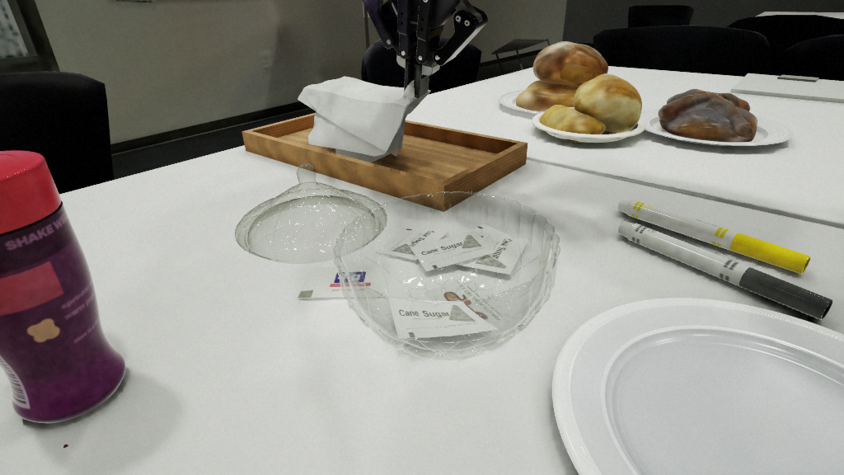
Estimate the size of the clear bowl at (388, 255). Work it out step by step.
Actual size ≈ 10.8 cm
Edge pixels: (338, 276), (555, 276)
Size in the image = 555 - 338 = 217 px
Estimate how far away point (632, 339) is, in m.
0.260
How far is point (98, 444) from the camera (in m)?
0.214
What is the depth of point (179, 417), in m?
0.227
